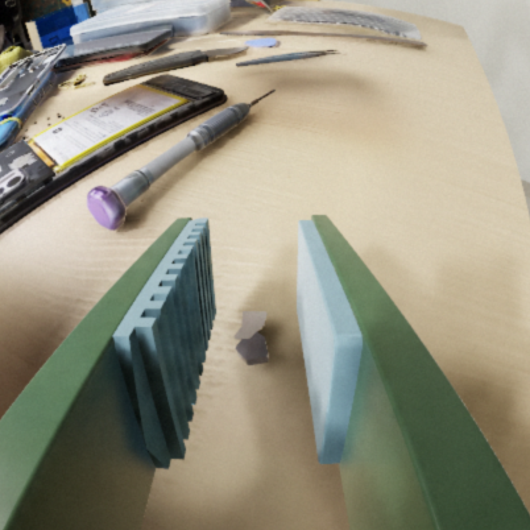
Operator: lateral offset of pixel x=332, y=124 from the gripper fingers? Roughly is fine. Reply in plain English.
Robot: 4 cm to the right, roughly.
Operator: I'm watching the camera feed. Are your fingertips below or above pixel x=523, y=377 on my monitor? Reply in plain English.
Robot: The fingertips appear above pixel x=523, y=377 in the photo.
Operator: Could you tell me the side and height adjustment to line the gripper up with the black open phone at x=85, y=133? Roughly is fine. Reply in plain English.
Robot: 10 cm to the left and 3 cm up, roughly.
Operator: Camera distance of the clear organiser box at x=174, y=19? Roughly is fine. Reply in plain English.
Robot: I'd estimate 30 cm.
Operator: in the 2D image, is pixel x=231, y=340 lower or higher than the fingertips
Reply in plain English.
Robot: In the 2D image, pixel x=231, y=340 appears lower than the fingertips.
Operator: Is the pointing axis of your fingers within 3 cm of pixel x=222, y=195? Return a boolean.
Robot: true
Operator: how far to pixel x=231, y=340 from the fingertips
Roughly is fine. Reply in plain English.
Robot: Close to 3 cm.
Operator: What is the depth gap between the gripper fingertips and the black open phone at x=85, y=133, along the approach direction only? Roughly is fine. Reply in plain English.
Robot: 11 cm along the approach axis.
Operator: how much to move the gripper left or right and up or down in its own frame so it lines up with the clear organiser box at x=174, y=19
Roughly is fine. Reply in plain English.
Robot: The alignment correction needed for the clear organiser box at x=174, y=19 in gripper coordinates is 9 cm to the left and 15 cm up.
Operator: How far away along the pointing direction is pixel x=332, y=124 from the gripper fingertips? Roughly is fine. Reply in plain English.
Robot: 12 cm more.
